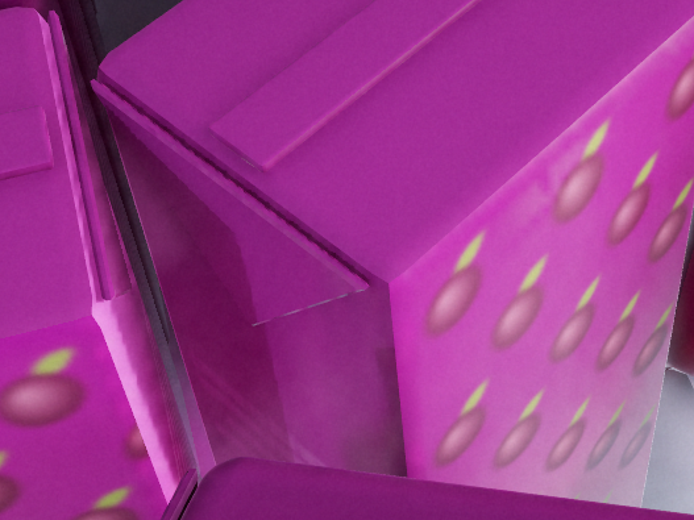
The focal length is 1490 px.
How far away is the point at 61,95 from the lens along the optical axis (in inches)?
5.28

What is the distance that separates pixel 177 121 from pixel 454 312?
29 mm

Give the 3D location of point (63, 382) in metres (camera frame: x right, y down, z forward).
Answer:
(-0.023, 0.010, 0.123)

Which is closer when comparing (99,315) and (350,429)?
(99,315)

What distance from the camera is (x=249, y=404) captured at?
16.2 cm

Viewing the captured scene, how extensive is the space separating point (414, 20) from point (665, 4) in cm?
2.3

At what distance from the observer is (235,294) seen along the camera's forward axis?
14.1 centimetres

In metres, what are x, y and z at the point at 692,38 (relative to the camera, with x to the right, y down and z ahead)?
(0.031, -0.020, 0.133)

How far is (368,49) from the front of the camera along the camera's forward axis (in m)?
0.131

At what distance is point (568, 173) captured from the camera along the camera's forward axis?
129mm

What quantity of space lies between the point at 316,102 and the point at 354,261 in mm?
16

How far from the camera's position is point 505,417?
0.150m

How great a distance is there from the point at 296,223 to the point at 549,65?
27 mm

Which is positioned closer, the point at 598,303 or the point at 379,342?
the point at 379,342

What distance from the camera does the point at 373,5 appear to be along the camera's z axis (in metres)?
0.134

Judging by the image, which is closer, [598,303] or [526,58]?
[526,58]

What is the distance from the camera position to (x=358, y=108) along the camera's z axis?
0.128m

